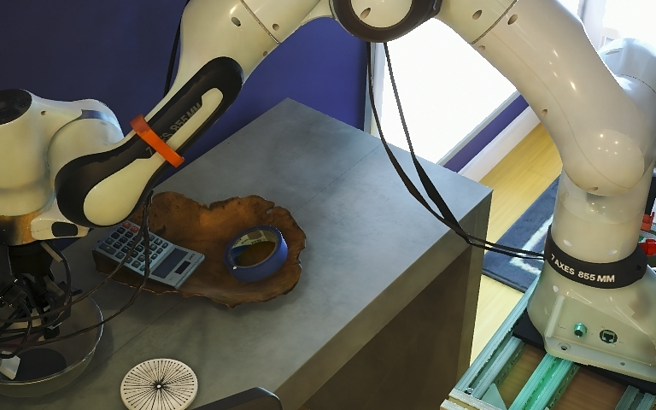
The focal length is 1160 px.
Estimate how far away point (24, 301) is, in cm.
133.3
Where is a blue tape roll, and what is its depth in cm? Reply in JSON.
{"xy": [272, 260], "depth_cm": 170.1}
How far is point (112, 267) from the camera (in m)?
1.71
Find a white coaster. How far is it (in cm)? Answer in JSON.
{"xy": [169, 379], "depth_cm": 157.8}
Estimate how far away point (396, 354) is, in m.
2.24
